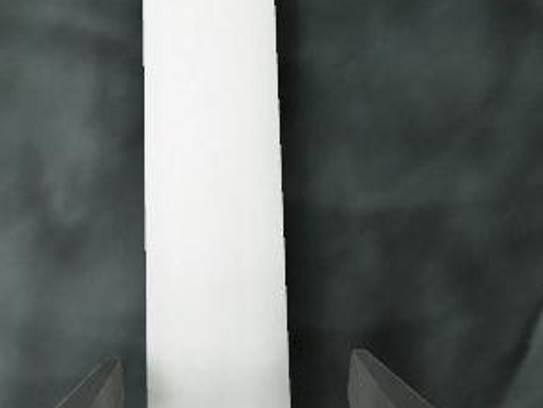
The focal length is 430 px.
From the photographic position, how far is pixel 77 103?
0.374ft

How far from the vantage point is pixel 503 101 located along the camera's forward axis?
0.130m

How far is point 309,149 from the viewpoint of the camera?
125 mm

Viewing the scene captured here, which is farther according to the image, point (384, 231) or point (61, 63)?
point (384, 231)

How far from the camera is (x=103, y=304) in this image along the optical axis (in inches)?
4.92

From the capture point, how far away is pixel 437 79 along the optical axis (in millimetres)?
126

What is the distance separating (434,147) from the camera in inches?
5.11

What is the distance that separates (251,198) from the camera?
0.093 metres

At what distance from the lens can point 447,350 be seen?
141 mm

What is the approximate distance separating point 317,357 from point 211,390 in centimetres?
4.8

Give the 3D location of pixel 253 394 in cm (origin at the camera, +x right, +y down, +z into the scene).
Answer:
(-0.5, 4.0, 9.7)

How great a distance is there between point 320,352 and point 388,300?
0.025 metres

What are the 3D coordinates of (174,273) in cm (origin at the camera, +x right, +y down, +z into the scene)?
(-2.2, 1.4, 9.3)

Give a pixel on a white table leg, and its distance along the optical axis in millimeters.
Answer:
(236,319), 94 millimeters

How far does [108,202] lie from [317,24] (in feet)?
0.257

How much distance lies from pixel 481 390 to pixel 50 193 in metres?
0.141
